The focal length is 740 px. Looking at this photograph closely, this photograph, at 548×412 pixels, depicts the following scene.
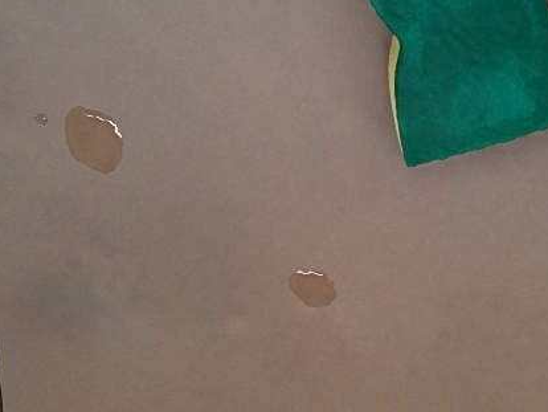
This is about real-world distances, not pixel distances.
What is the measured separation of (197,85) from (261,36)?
0.03m

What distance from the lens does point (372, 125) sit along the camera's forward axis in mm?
310

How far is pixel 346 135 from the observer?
0.31 meters

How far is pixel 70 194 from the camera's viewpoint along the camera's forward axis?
0.33 m

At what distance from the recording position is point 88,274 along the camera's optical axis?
0.35m

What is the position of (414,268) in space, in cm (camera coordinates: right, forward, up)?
(6.6, 34.0, -2.9)

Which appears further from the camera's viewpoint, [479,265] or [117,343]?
[117,343]

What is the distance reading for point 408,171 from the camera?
31.9cm

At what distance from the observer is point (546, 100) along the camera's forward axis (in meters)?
0.27

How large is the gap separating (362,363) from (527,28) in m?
0.18

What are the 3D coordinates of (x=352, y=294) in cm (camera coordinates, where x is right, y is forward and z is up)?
(3.8, 34.8, -4.2)

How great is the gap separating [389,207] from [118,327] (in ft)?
0.47

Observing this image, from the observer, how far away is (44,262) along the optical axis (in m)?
0.35

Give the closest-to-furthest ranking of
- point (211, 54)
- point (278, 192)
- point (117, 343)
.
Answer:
1. point (211, 54)
2. point (278, 192)
3. point (117, 343)

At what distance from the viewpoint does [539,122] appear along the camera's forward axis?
0.28 metres

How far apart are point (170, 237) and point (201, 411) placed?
103 mm

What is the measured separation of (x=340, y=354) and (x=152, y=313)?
0.09 meters

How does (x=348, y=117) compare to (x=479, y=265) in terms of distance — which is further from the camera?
(x=479, y=265)

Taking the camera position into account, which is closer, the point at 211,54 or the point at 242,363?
the point at 211,54

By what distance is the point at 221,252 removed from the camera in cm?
34.0

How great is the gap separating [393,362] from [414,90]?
15.2 centimetres

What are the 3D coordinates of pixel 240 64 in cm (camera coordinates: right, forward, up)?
(-1.3, 30.2, 5.7)

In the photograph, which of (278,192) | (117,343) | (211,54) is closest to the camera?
(211,54)
